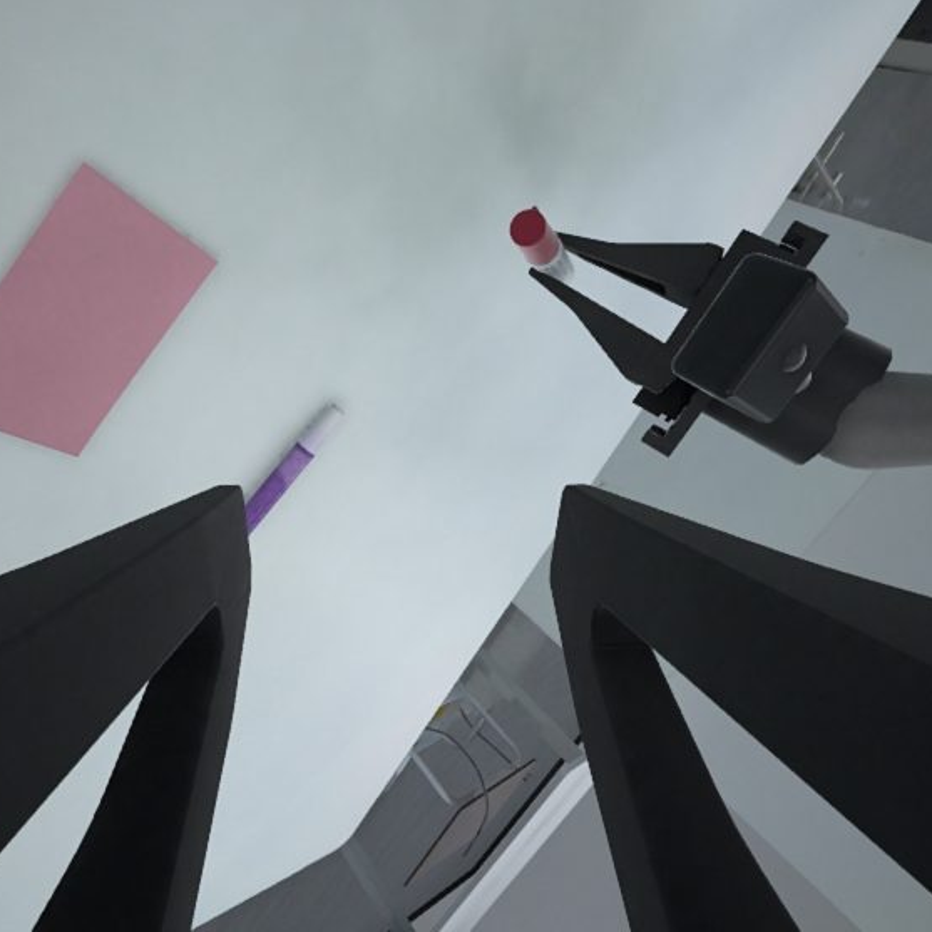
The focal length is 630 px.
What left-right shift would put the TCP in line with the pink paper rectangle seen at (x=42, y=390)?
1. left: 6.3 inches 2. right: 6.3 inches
1
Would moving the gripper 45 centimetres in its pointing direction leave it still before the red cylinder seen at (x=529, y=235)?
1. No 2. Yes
1
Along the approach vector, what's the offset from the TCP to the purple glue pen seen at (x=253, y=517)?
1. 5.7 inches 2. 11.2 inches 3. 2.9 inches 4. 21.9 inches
2
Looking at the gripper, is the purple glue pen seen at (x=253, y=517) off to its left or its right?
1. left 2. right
1
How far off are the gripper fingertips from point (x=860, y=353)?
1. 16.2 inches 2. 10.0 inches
2
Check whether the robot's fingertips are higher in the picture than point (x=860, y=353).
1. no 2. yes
1
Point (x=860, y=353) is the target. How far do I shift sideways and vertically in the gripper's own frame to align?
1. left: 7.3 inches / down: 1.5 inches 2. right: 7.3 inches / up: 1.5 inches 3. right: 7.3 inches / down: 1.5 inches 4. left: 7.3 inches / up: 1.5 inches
3
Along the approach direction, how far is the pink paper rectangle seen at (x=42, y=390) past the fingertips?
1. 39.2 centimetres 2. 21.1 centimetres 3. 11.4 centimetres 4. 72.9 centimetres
2
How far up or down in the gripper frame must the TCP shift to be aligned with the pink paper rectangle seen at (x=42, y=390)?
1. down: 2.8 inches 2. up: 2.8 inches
1
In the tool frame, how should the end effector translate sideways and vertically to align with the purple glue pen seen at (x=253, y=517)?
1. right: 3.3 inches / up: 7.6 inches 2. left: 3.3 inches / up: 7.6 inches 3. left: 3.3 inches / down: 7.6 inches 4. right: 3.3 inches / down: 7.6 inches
3
